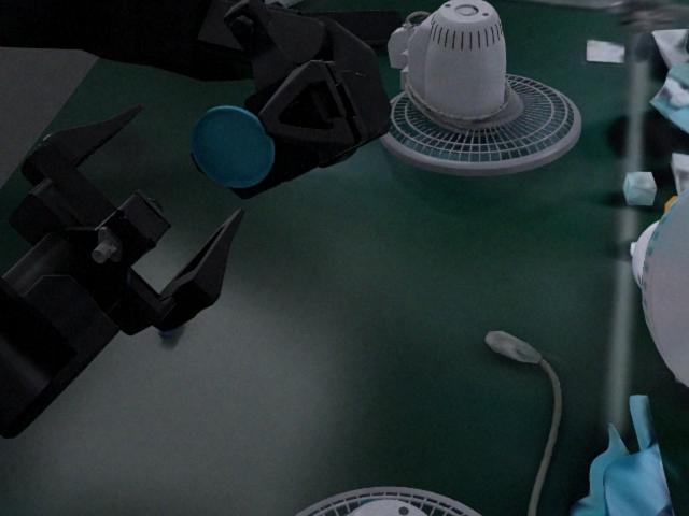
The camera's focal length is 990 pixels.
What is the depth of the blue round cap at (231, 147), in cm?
66.0
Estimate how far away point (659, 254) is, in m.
0.761
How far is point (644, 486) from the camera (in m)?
0.742
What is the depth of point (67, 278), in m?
0.539
